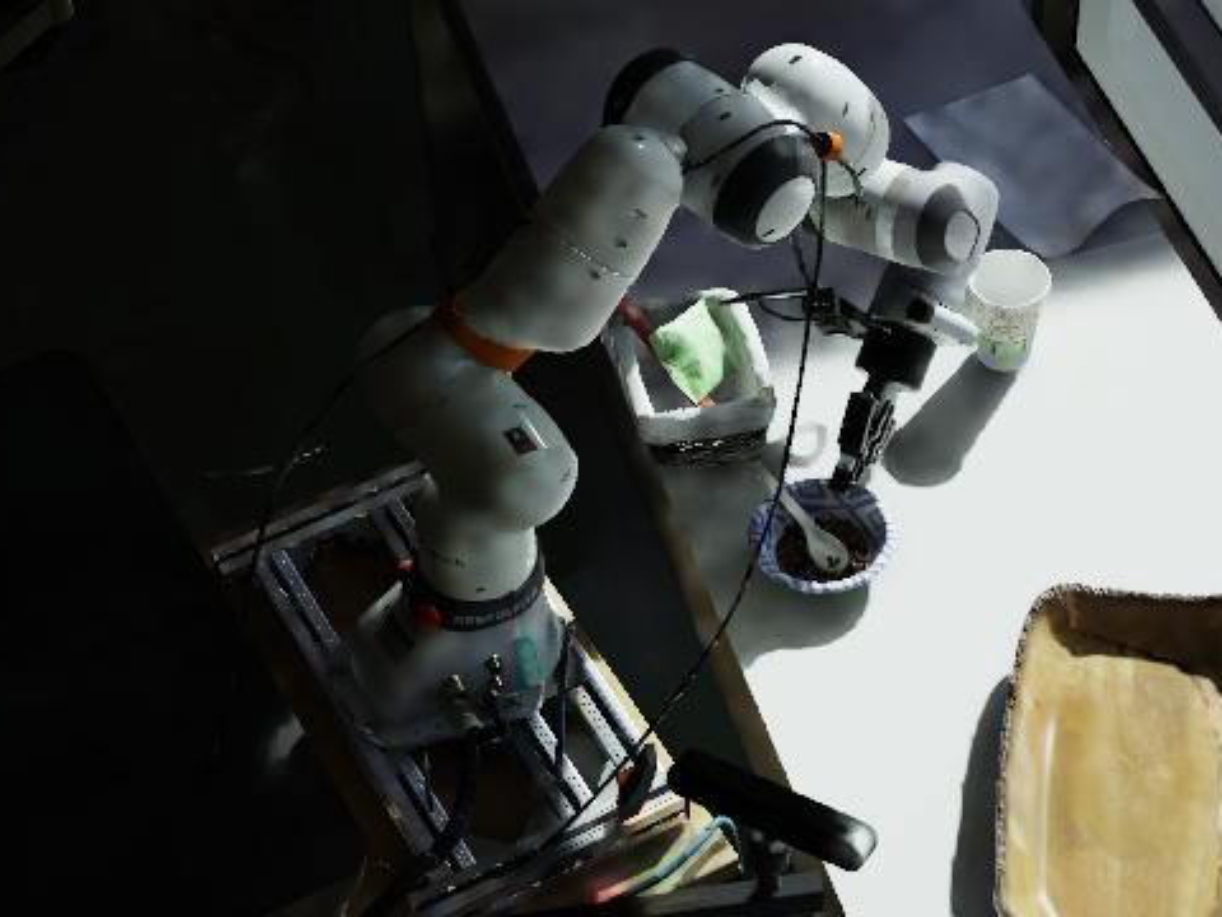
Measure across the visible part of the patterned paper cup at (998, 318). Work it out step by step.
Actual size ≈ 13.2 cm
Edges: (986, 366), (1018, 249)
Size in pixels = √((1018 - 986)² + (366 - 249)²) = 121 px
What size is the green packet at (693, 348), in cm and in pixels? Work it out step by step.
Actual size ≈ 8.2 cm
Edges: (674, 320), (718, 384)
Size in pixels = √((718 - 674)² + (384 - 320)²) = 78 px
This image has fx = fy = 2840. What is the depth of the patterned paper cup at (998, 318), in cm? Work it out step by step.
Distance from the camera = focal length · actual size / size in pixels = 2840 · 13.2 / 121 = 309.8 cm
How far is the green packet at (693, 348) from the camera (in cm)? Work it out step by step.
Distance from the camera = focal length · actual size / size in pixels = 2840 · 8.2 / 78 = 298.6 cm
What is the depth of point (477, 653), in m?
2.675
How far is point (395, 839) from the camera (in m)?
2.689
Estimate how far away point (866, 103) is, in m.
2.604
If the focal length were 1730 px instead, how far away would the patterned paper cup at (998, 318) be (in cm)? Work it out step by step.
Distance from the camera = focal length · actual size / size in pixels = 1730 · 13.2 / 121 = 188.7 cm
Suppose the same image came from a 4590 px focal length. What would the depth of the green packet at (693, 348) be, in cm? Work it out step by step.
Distance from the camera = focal length · actual size / size in pixels = 4590 · 8.2 / 78 = 482.5 cm
